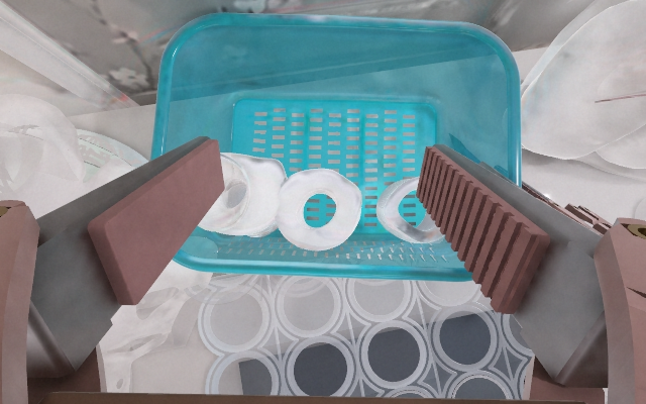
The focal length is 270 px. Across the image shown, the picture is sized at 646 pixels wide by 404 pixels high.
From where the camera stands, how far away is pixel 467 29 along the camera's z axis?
0.755 ft

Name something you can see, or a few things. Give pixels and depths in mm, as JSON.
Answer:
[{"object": "blue plastic basket", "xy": [238, 75], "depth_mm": 275}]

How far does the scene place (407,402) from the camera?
0.022 metres

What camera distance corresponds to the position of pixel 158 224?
6.2 cm

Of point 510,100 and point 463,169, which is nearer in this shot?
point 463,169

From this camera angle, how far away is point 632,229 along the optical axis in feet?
0.127

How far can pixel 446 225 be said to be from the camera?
3.16 inches

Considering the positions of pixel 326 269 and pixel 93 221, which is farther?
pixel 326 269

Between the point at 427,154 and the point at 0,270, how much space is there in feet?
0.326

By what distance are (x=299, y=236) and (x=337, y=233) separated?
0.034 metres

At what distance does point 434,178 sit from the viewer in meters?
0.089

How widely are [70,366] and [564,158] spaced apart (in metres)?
0.388

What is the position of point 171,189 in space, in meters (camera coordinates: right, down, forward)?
(-0.037, -0.003, 0.066)

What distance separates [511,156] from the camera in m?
0.222

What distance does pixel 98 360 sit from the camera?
0.048m

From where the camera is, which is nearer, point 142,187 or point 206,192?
point 142,187

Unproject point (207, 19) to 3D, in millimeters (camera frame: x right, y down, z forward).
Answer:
(-95, -150, 226)

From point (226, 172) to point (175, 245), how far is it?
17.5 centimetres
